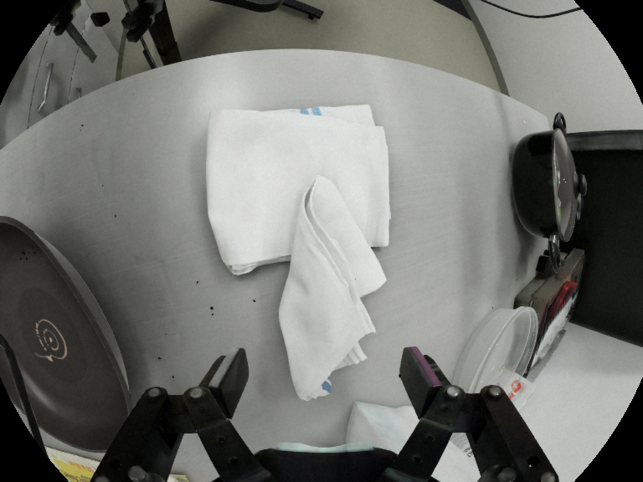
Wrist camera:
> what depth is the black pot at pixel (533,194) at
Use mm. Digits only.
326
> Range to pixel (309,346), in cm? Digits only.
21.0
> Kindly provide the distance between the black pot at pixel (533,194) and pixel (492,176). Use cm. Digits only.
9.7
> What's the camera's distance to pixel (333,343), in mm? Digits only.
201
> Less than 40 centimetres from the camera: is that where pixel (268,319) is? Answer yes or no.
Yes
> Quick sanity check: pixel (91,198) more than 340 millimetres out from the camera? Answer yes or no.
No
